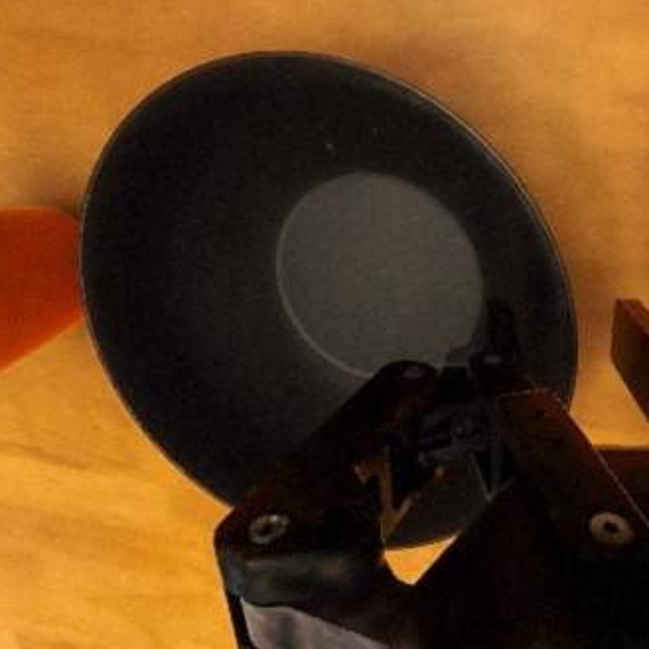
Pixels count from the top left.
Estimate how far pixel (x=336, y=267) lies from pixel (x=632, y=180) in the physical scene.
About 125 millimeters.
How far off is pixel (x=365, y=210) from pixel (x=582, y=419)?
About 130 millimeters.
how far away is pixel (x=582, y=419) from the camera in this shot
About 215 millimeters.
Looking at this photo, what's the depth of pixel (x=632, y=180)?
About 171 millimeters.
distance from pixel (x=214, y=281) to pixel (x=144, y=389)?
About 50 millimeters.
